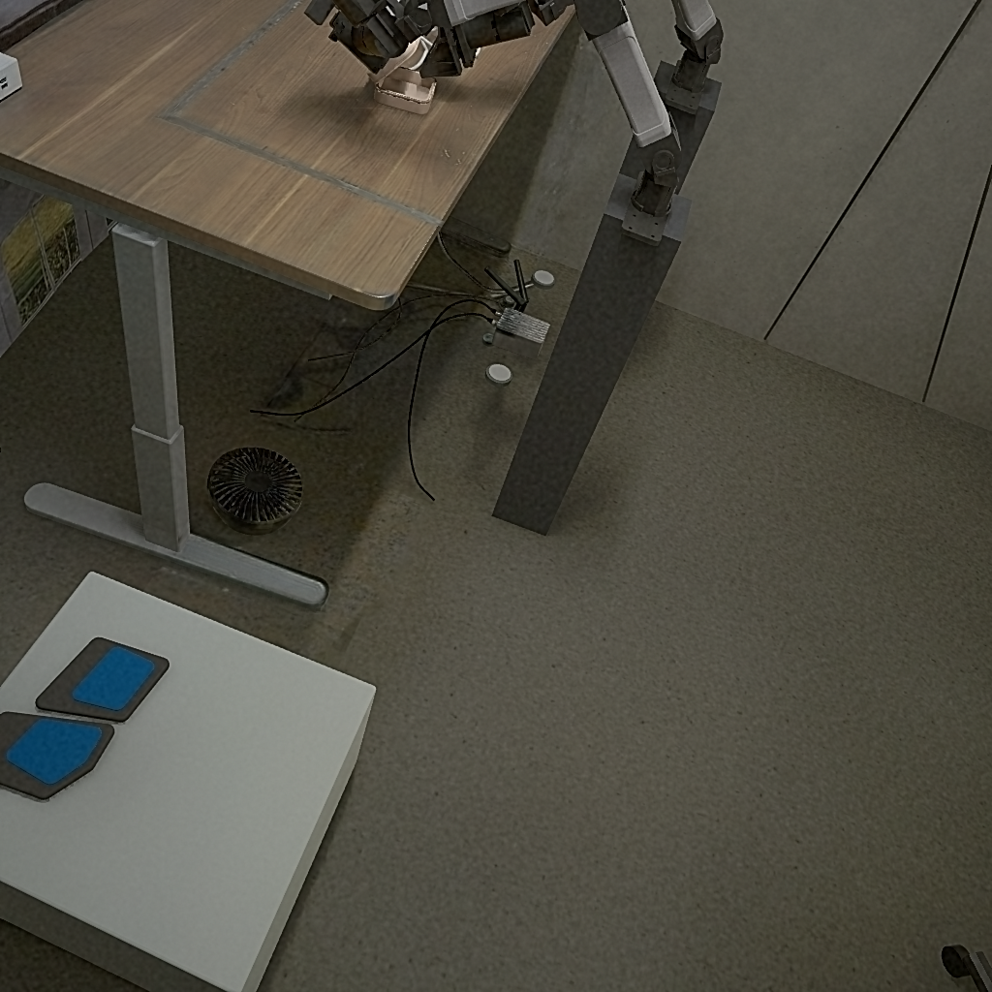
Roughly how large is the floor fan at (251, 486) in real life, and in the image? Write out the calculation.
Actual size ~ 20.9 cm
Endpoints: (221, 456), (287, 522)
Size in pixels = sqrt((287 - 221)**2 + (522 - 456)**2) = 93 px
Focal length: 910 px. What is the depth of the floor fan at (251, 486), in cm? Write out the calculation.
Depth = focal length * actual size / size in pixels = 910 * 20.9 / 93 = 204.5 cm
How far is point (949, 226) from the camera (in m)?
2.449
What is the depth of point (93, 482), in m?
2.005
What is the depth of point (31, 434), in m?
2.046
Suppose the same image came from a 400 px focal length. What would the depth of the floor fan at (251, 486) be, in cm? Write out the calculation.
Depth = focal length * actual size / size in pixels = 400 * 20.9 / 93 = 89.9 cm
